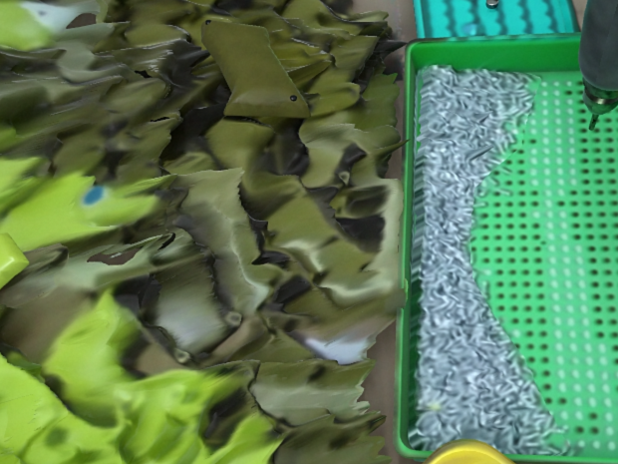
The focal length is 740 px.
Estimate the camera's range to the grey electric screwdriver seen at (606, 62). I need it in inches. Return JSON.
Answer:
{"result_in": 11.9}
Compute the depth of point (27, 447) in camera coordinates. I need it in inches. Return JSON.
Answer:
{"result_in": 14.7}
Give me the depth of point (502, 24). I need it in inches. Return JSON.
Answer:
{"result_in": 18.6}
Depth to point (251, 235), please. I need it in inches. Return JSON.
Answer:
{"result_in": 16.0}
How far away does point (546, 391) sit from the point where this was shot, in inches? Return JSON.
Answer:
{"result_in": 14.3}
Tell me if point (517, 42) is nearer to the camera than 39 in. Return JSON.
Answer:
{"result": true}
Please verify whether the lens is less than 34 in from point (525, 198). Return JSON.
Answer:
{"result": true}
